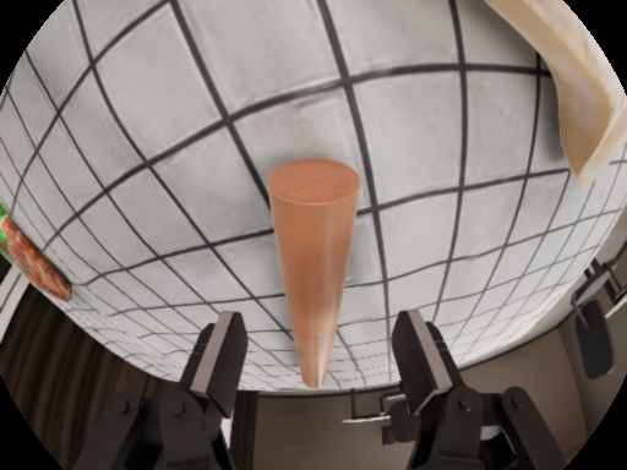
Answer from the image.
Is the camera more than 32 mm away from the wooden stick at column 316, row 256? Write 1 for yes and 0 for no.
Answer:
1
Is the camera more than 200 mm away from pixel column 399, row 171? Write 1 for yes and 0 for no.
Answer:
0
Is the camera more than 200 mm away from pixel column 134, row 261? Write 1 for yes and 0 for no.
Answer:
0
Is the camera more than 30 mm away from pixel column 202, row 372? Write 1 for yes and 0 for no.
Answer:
1
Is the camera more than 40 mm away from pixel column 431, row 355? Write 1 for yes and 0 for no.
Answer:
1
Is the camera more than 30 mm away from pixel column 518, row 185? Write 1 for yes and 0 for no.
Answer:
1
